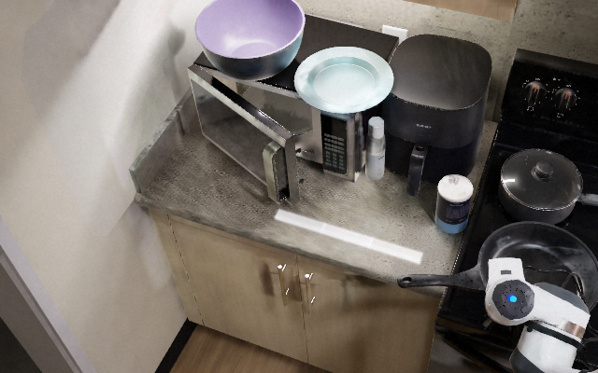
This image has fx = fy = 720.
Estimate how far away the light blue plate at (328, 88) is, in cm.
180.4
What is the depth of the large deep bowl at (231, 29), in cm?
189.4
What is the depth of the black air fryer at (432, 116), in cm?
190.7
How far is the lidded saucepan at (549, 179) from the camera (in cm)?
169.8
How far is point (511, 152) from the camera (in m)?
1.938
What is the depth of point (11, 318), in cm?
183.8
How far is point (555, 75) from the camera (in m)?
1.743
